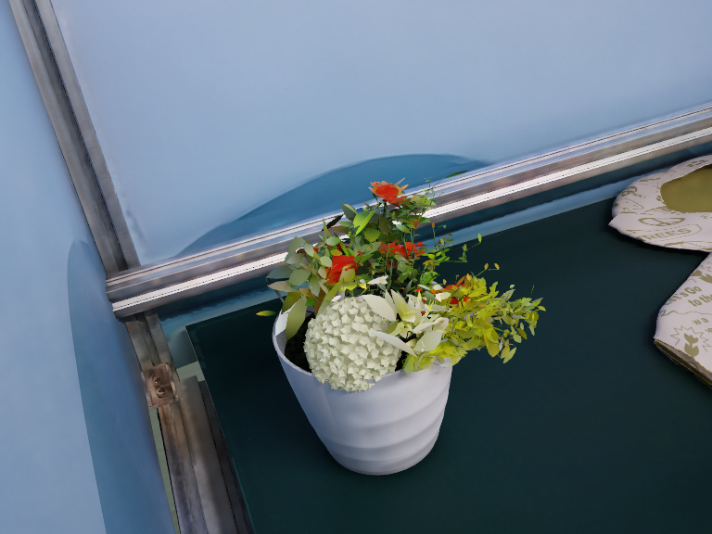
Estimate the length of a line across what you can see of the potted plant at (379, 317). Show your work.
Physical size ≈ 14.6 cm
Opposite edges: (305, 240), (448, 388)
Size in the image = √((448 - 305)² + (388 - 240)²) = 206 px
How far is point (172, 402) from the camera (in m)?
0.776
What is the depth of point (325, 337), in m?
0.499
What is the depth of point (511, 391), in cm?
64.2
